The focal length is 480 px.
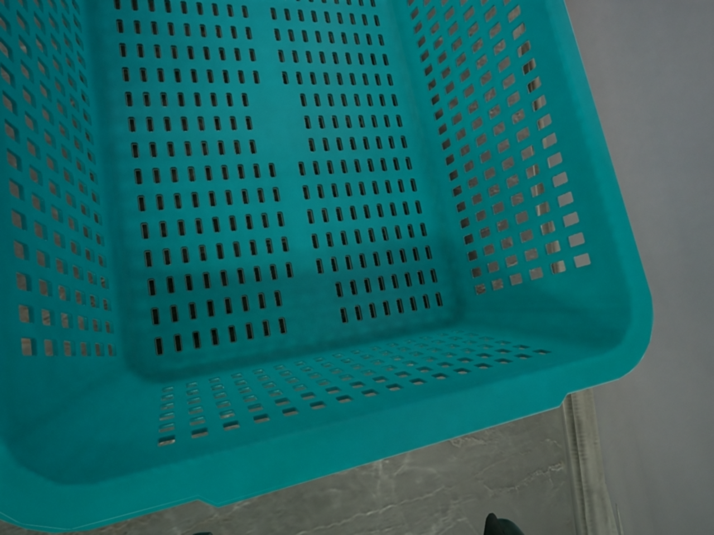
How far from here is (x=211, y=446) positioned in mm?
148

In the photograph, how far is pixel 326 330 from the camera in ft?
0.888

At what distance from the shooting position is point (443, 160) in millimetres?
308

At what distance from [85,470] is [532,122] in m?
0.246

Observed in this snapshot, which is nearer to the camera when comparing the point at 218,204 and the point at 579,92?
the point at 579,92

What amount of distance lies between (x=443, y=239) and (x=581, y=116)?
10.9 cm

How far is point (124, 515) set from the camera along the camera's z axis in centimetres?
13.4

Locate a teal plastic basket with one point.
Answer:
[90,442]

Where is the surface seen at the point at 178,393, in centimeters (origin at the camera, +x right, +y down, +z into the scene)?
(-7.9, 5.6, 21.3)

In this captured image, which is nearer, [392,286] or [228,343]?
[228,343]

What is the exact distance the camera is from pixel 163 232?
0.258 meters

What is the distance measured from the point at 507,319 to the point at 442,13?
194mm

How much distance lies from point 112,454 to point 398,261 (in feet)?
0.618

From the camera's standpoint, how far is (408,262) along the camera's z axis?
11.70 inches

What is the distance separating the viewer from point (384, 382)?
0.196 metres

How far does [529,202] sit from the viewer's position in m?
0.256

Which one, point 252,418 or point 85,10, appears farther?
point 85,10

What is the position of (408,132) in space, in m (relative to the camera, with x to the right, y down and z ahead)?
(0.034, -0.090, 0.319)
